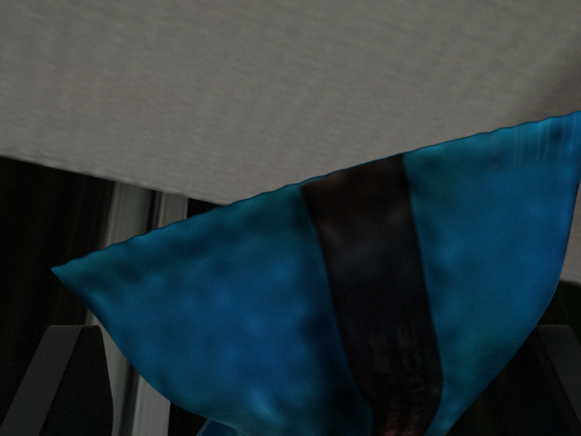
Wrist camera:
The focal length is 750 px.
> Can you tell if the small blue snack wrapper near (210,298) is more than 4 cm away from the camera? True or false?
True
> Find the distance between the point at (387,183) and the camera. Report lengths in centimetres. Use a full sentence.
Seen from the camera, the point at (387,183) lies at a depth of 9.4 cm.
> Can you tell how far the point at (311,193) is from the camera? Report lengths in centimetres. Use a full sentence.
Measured from the camera, the point at (311,193) is 9.4 cm away.
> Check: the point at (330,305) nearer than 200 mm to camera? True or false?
True
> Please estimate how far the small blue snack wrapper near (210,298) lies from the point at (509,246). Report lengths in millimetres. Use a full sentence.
Measured point to point, the small blue snack wrapper near (210,298) and the point at (509,246) are 39 mm apart.
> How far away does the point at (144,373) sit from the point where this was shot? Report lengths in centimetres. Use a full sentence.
The point at (144,373) sits 9.9 cm from the camera.
